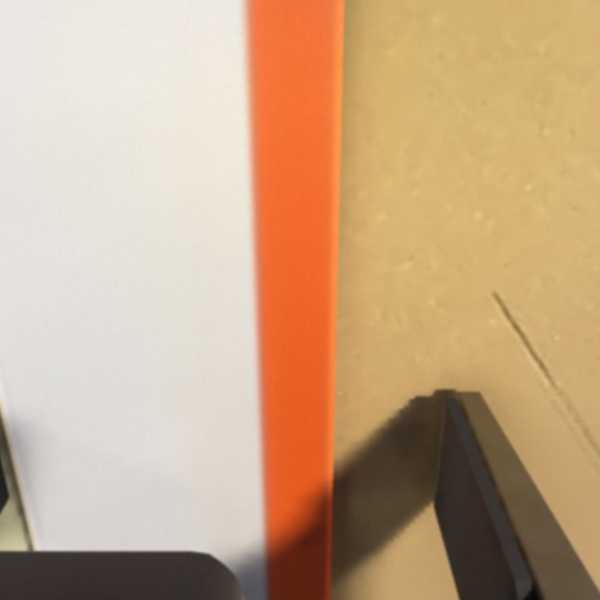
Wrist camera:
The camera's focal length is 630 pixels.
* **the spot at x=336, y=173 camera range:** 3.7 inches.
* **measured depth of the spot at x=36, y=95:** 3.4 inches.
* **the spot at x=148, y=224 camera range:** 3.8 inches.
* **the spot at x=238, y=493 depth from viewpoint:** 4.7 inches.
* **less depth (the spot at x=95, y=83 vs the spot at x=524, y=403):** The spot at x=95, y=83.
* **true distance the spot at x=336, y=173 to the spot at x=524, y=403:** 2.4 inches.
